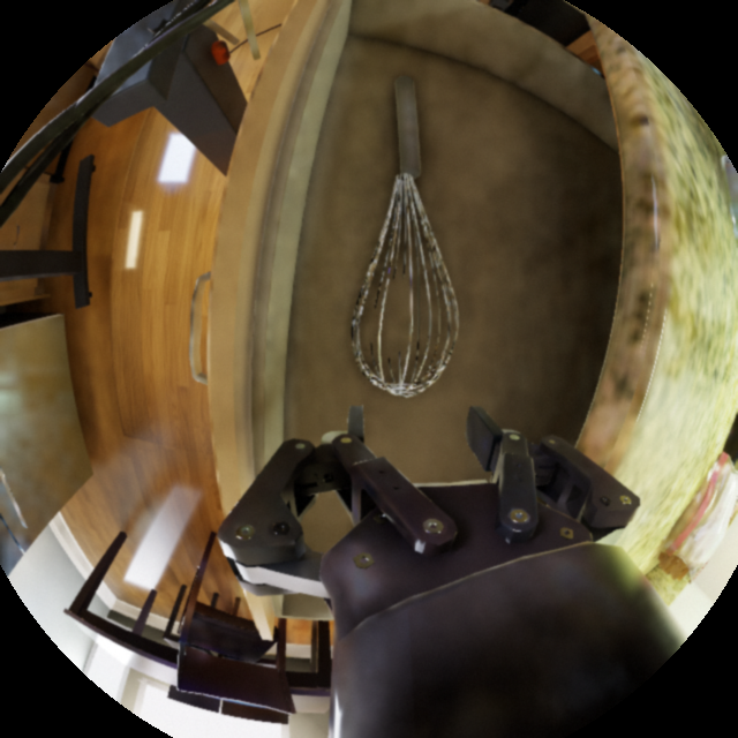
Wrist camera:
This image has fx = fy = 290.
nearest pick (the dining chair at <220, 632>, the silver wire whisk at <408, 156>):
the silver wire whisk
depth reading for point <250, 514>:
70 mm
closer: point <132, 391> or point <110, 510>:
point <132, 391>
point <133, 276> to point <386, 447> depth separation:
521 mm
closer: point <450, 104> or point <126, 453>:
point <450, 104>
